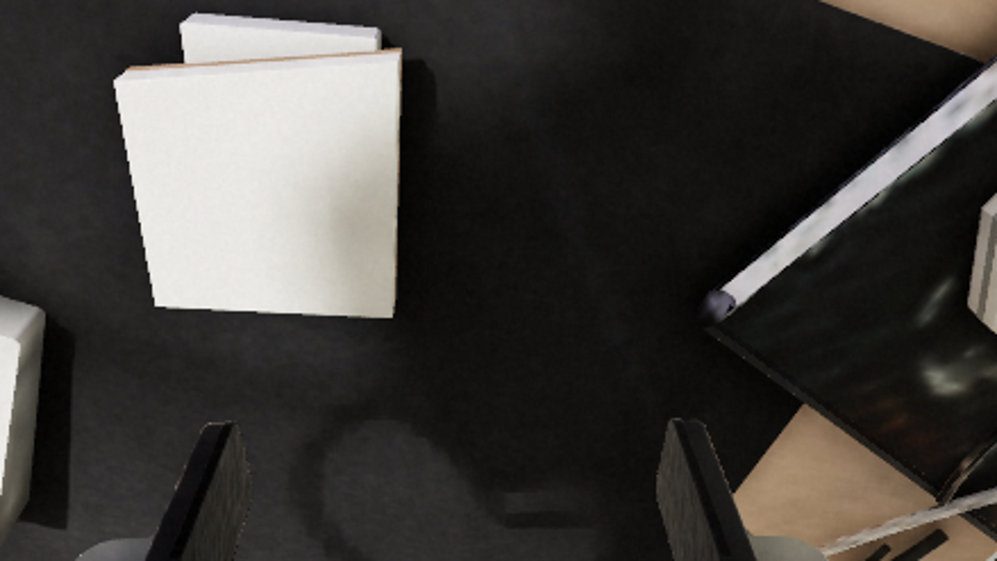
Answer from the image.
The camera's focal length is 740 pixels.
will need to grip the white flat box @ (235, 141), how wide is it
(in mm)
74 millimeters

